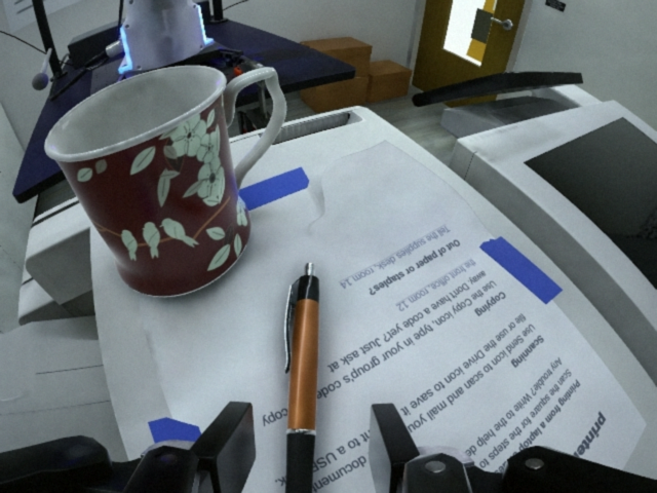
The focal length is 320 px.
Query: Estimate how far the pen near 307,328 lies from the red cup near 136,178 in the physical scene. (Unit: millimetres)
Result: Going straight from the red cup near 136,178 to the pen near 307,328 covers 96 mm.
Query: How far from point 611,129 is point 113,148? (Unit: millimetres)
Result: The distance of point 113,148 from point 611,129 is about 565 mm.
Query: I want to know how far the red cup near 136,178 is from the camera. (Unit: millimetres)
Result: The z-distance from the camera to the red cup near 136,178 is 108 mm.
Query: Between point 307,163 and point 181,80, which is further from where the shot was taken?
Result: Between point 181,80 and point 307,163, the greater distance from the camera belongs to point 307,163.
Query: Range to point 113,148? (Unit: millimetres)
Result: Point 113,148 is at a depth of 93 mm.
Query: Point 125,42 vs the pen near 307,328, which is nearer the lens?
Result: Between point 125,42 and the pen near 307,328, the lens is nearest to the pen near 307,328.
Query: Depth to point 184,55, please. (Unit: millimetres)
Result: Seen from the camera, point 184,55 lies at a depth of 441 mm.
